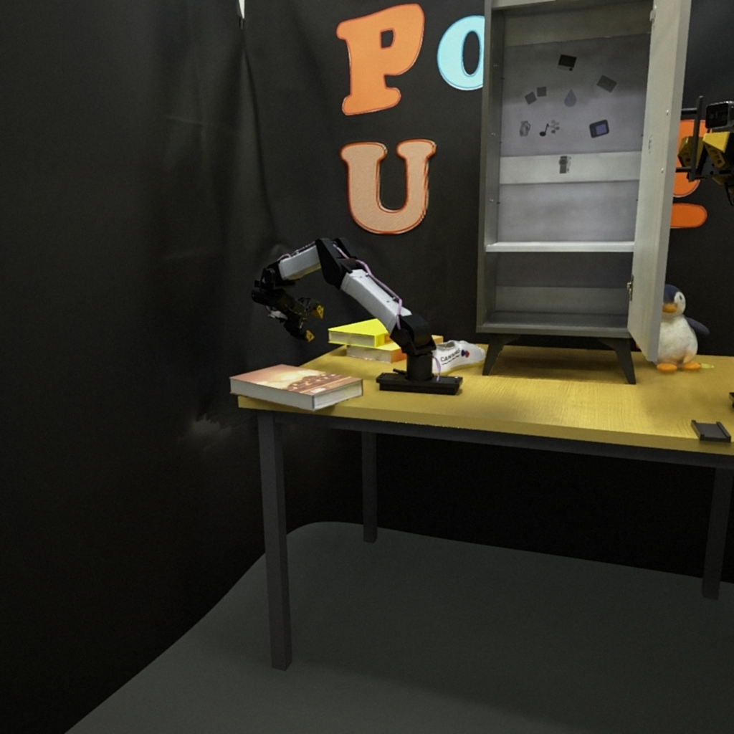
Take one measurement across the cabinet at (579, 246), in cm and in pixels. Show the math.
Actual size ≈ 33.8 cm
Opposite edges: (485, 246), (634, 246)
Size in the image = 634 − 485 = 149 px
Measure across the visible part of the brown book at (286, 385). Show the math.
Actual size ≈ 29.6 cm
Opposite edges: (233, 376), (354, 398)
Size in the image = √((354 − 233)² + (398 − 376)²) = 123 px
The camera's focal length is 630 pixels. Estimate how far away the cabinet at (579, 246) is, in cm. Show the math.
Depth = focal length × actual size ÷ size in the image = 630 × 33.8 ÷ 149 = 142.9 cm
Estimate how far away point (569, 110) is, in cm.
167.6
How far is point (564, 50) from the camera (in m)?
1.65
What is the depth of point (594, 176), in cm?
168.7
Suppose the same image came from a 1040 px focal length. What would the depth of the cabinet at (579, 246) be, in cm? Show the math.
Depth = focal length × actual size ÷ size in the image = 1040 × 33.8 ÷ 149 = 235.9 cm
